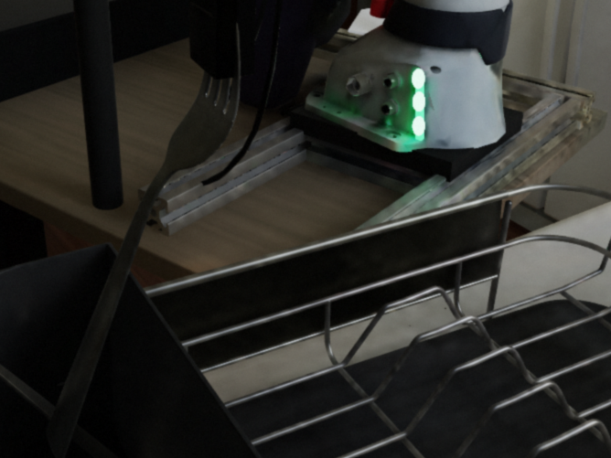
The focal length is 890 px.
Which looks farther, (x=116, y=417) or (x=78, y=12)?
(x=78, y=12)

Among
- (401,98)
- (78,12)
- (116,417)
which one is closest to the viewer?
(116,417)

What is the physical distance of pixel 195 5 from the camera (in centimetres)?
28.1

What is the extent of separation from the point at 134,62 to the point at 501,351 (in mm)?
945

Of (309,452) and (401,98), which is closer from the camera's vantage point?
(309,452)

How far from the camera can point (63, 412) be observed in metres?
0.33

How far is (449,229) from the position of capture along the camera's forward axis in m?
0.52

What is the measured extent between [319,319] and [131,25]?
88.8 centimetres

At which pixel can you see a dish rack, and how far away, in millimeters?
(580,451), 482 millimeters

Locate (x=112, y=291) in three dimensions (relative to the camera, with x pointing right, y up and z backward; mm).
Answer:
(-67, -22, -309)

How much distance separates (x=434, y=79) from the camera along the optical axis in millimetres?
887

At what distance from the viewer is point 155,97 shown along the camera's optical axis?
3.833 ft

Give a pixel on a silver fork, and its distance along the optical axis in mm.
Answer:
(182, 154), 297 mm

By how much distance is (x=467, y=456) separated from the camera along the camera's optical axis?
1.559ft

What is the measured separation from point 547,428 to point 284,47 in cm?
68.4

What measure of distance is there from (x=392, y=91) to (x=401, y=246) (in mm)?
442

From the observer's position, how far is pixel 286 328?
0.49m

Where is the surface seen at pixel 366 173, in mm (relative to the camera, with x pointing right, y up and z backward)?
(66, 61, -969)

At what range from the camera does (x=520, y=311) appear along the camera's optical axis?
57.9 cm
